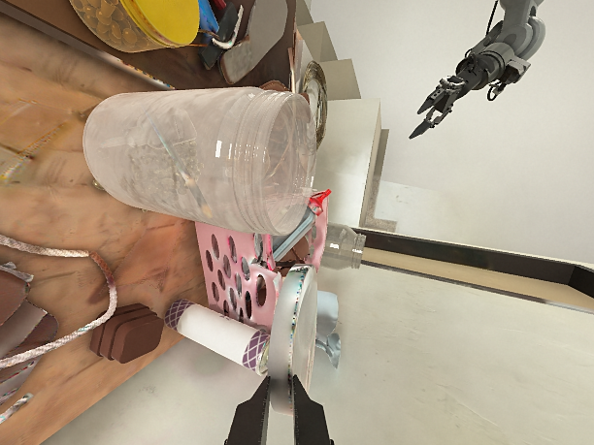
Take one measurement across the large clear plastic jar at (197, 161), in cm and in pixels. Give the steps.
Real size ≈ 10.5 cm
Opposite edges: (190, 220), (207, 89)
Apparent size = √((207 - 190)² + (220 - 89)²) = 132 px
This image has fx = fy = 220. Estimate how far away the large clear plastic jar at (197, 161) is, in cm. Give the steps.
Distance = focal length · real size / apparent size = 220 · 10.5 / 132 = 17.5 cm
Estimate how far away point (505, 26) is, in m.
0.480
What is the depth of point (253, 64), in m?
0.351
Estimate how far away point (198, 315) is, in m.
0.317
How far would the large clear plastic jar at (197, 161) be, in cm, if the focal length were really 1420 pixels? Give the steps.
Distance = focal length · real size / apparent size = 1420 · 10.5 / 132 = 113.0 cm
